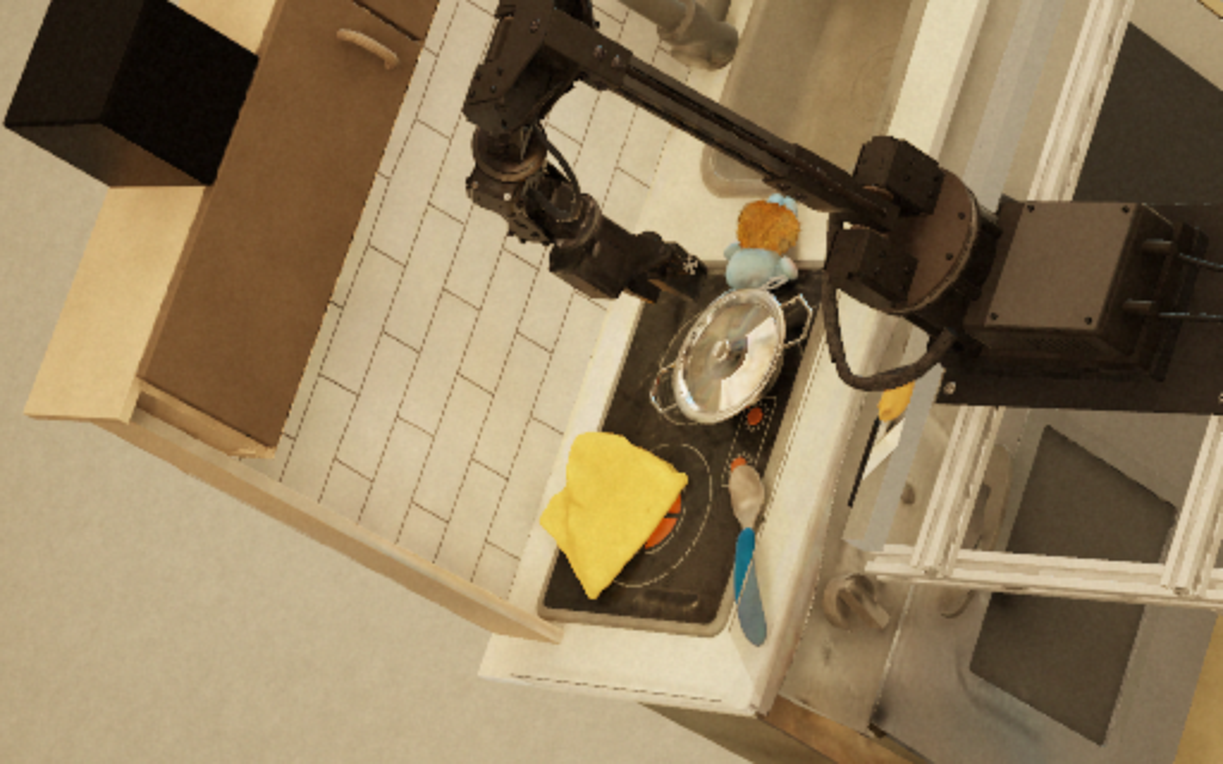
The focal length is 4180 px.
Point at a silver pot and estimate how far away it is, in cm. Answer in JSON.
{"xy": [679, 383], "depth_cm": 290.9}
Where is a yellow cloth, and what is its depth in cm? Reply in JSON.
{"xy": [607, 528], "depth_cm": 292.5}
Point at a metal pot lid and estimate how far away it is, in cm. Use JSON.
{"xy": [734, 356], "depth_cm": 287.9}
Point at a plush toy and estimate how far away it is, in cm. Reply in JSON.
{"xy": [763, 251], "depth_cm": 292.2}
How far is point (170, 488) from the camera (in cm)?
459.2
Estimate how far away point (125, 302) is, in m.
2.70
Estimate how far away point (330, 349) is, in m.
2.89
